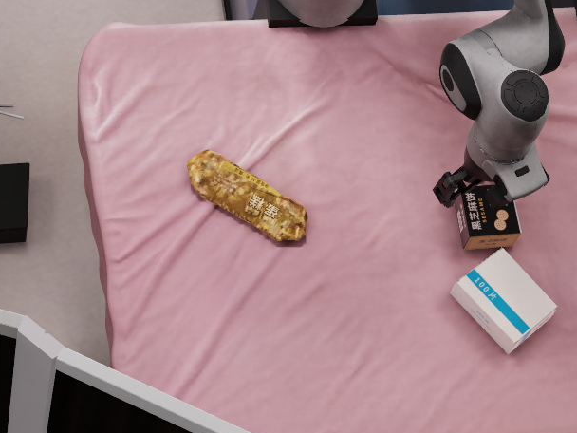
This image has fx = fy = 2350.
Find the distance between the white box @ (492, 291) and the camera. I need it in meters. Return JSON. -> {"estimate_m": 3.51}
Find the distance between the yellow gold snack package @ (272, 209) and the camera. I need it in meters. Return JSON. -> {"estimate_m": 3.53}
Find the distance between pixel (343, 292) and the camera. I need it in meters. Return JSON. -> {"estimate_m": 3.52}
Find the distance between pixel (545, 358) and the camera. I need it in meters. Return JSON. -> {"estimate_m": 3.53}
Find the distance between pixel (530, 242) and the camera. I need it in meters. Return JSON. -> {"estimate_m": 3.60}
